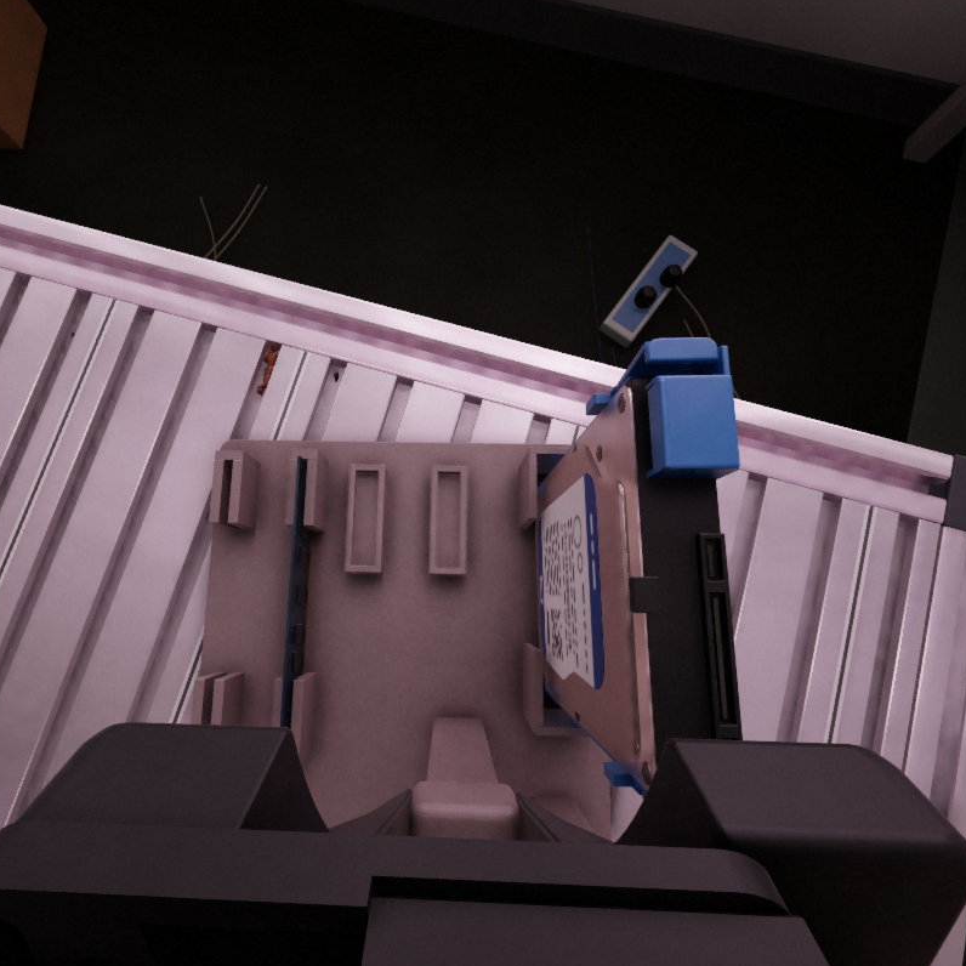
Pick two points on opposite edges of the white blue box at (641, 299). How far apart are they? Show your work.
Physical span ≈ 26.0 cm
Endpoints: (612, 338), (684, 244)
Apparent span = √((684 − 612)² + (338 − 244)²) = 118 px
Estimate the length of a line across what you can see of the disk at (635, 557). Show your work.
Physical span ≈ 11.0 cm
Endpoints: (634, 358), (638, 794)
Apparent span = √((638 − 634)² + (794 − 358)²) = 436 px
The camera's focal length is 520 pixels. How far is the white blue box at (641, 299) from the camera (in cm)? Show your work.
Distance from the camera = focal length × physical span / apparent span = 520 × 26.0 / 118 = 114.6 cm
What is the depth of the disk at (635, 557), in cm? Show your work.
Distance from the camera = focal length × physical span / apparent span = 520 × 11.0 / 436 = 13.1 cm
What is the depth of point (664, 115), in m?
1.208
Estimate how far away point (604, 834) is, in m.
0.251
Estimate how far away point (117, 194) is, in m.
1.227
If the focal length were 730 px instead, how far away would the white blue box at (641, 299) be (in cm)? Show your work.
Distance from the camera = focal length × physical span / apparent span = 730 × 26.0 / 118 = 160.8 cm
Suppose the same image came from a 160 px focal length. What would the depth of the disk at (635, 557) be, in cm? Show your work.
Distance from the camera = focal length × physical span / apparent span = 160 × 11.0 / 436 = 4.0 cm
